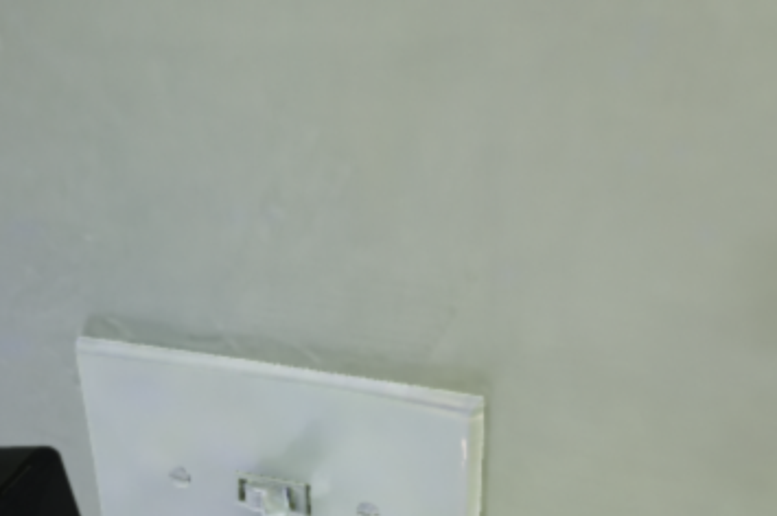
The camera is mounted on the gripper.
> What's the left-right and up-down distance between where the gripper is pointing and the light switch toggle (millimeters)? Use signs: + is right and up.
(-59, -82)
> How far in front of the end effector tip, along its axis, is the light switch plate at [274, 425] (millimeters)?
94
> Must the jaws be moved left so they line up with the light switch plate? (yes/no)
yes
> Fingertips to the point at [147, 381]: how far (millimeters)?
153
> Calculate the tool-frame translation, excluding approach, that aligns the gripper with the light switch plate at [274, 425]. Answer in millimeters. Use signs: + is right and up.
(-61, -63)
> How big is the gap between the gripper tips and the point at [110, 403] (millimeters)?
167
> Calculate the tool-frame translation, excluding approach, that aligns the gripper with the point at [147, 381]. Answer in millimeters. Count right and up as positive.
(-99, -55)
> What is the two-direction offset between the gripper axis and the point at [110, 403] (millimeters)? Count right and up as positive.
(-113, -63)
